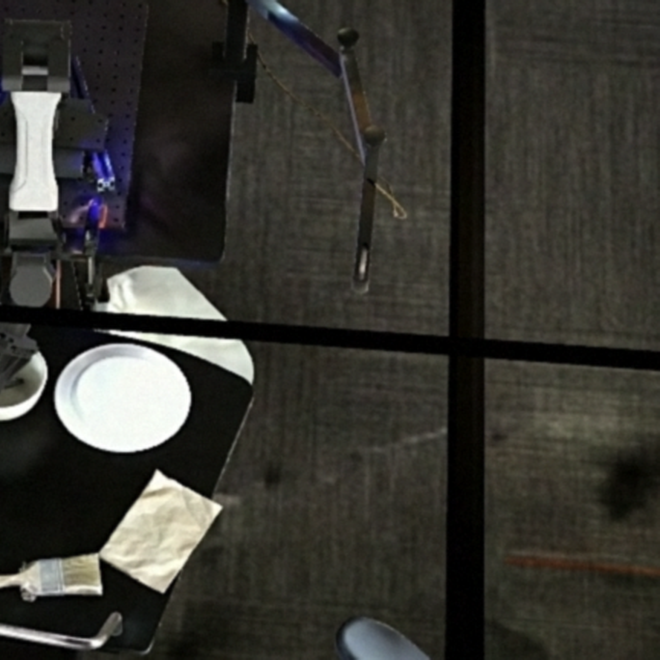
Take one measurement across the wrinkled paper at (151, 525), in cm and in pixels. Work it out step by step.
Physical span ≈ 10.7 cm
Edges: (128, 510), (190, 552)
Apparent span = √((190 − 128)² + (552 − 510)²) = 75 px
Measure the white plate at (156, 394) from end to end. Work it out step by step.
Physical span ≈ 19.3 cm
Edges: (55, 397), (190, 397)
Apparent span = 190 − 55 = 135 px
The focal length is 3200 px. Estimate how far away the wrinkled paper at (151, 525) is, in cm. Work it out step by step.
Depth = focal length × physical span ÷ apparent span = 3200 × 10.7 ÷ 75 = 456.5 cm
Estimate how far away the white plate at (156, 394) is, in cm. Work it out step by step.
Depth = focal length × physical span ÷ apparent span = 3200 × 19.3 ÷ 135 = 457.5 cm
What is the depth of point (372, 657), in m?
4.36
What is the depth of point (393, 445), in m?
5.37
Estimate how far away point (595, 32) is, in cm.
598.2
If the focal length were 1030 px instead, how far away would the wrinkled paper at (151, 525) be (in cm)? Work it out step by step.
Depth = focal length × physical span ÷ apparent span = 1030 × 10.7 ÷ 75 = 146.9 cm
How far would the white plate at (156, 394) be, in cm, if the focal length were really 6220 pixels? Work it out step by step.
Depth = focal length × physical span ÷ apparent span = 6220 × 19.3 ÷ 135 = 889.2 cm
